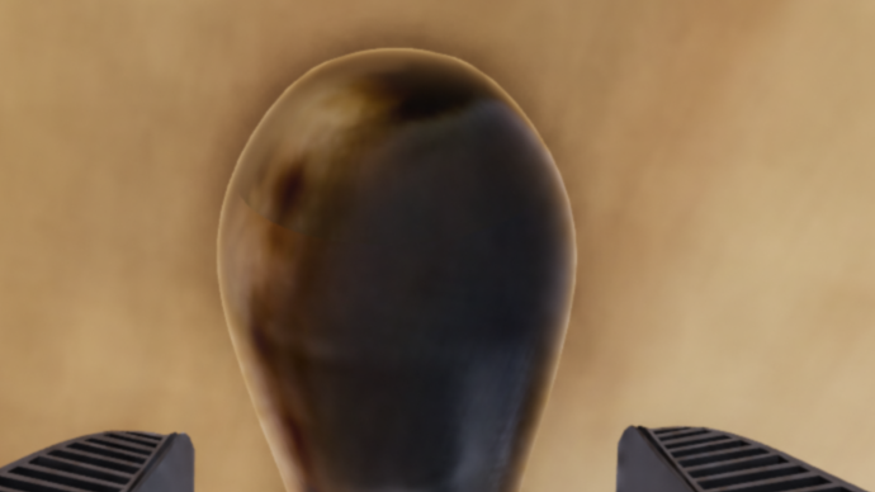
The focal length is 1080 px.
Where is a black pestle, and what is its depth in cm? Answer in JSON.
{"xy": [434, 233], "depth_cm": 12.1}
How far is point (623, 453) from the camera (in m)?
0.14
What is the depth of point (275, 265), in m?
0.13
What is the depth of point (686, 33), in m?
0.16
